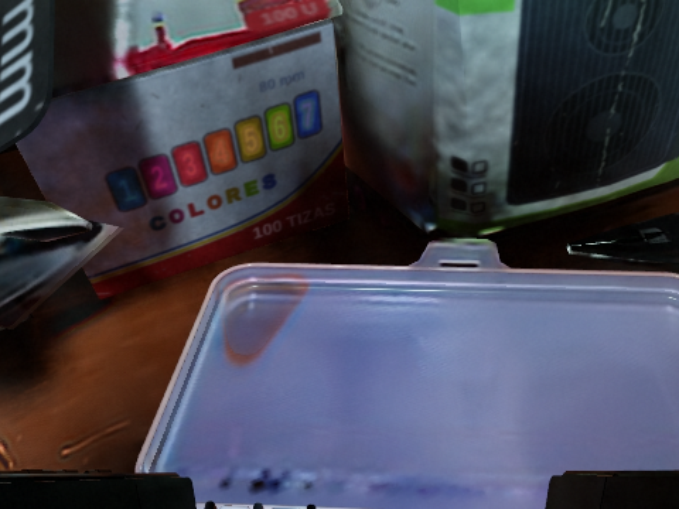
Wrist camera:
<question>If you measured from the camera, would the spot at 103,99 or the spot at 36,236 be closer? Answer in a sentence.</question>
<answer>Looking at the spot at 103,99 and the spot at 36,236, the camera sits closer to the spot at 36,236.</answer>
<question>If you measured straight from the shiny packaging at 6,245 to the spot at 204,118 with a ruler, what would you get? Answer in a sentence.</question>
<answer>The segment joining the shiny packaging at 6,245 and the spot at 204,118 has a length of 0.061 meters.</answer>
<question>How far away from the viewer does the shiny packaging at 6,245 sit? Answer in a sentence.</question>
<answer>Seen from the camera, the shiny packaging at 6,245 lies at a depth of 0.156 meters.</answer>
